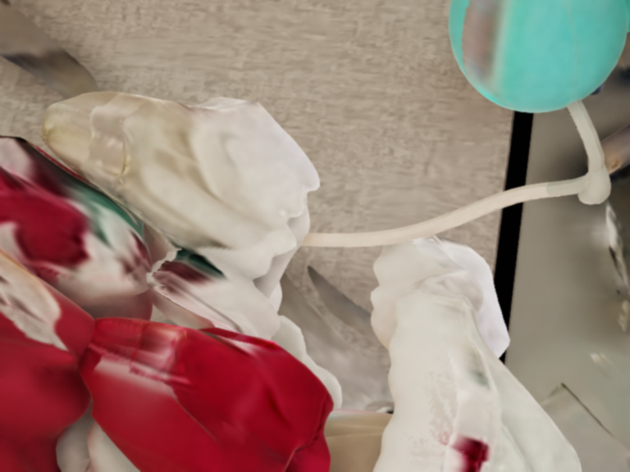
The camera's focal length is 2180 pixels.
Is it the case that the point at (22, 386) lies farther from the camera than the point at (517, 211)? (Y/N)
N
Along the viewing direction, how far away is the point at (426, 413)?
about 0.466 m
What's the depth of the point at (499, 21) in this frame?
about 0.455 m
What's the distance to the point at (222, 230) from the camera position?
about 0.529 m
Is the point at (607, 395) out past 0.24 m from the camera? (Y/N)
Y
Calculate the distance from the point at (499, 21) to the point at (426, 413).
about 0.085 m
